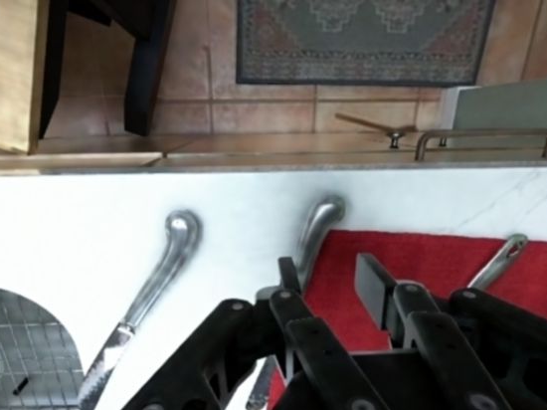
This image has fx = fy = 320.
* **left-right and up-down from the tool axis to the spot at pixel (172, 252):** 98 mm to the left, 19 mm down
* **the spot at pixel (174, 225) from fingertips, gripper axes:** 95 mm to the left, 3 mm up, 75 mm forward
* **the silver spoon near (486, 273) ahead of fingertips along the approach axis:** 89 mm
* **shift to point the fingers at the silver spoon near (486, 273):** 162 mm to the right, 46 mm down
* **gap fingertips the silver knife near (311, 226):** 77 mm
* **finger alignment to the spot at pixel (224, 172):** 58 mm to the left, 39 mm up
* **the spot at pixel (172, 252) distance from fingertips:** 125 mm
